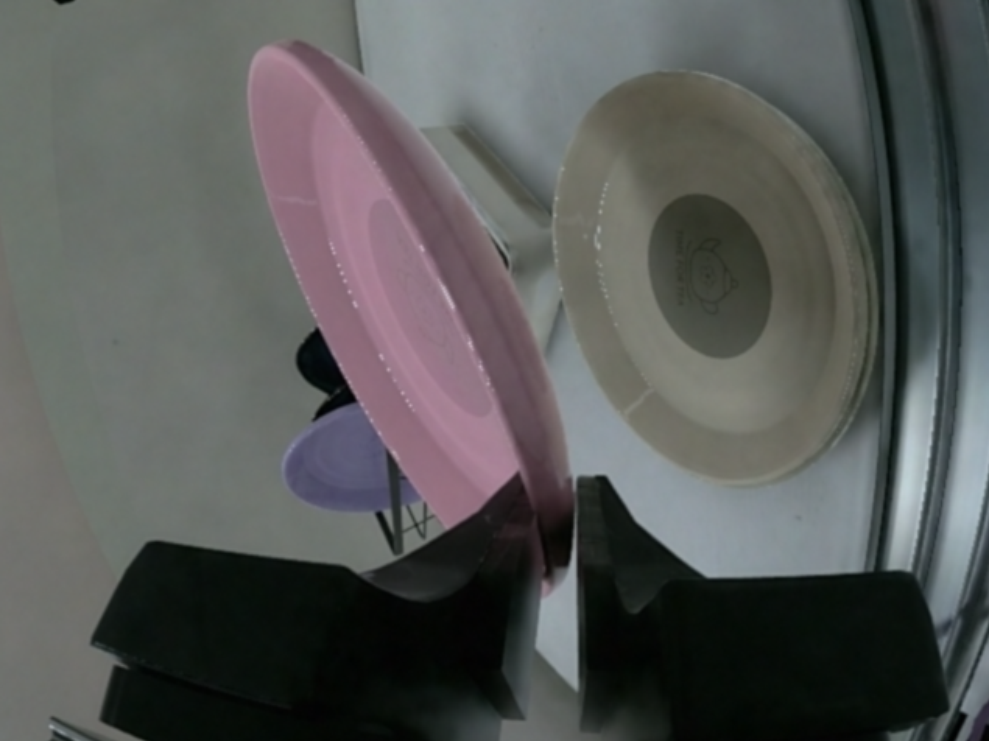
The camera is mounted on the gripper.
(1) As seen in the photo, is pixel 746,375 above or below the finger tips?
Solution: above
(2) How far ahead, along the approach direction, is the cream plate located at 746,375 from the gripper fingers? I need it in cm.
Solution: about 10.5 cm
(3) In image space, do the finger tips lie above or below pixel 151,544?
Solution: above
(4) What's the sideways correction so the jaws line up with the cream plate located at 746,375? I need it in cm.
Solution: right: 8.6 cm
